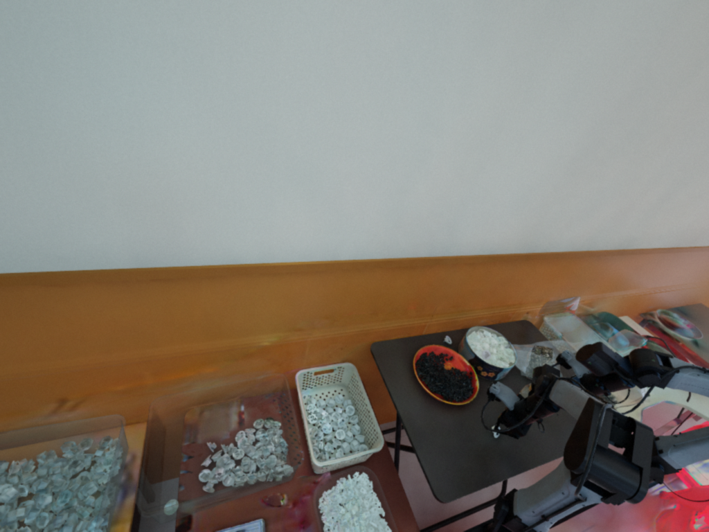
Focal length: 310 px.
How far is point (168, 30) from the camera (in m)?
0.45
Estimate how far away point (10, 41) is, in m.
0.41
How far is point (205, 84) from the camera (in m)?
0.51
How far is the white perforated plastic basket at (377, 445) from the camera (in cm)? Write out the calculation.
Physical size ≈ 22.6 cm
Edges: (303, 423), (372, 409)
Size in the image = √((372 - 303)² + (423 - 409)²) = 70 px
Distance from the camera = focal length · physical size / size in the image = 310 · 22.6 / 70 = 100.1 cm
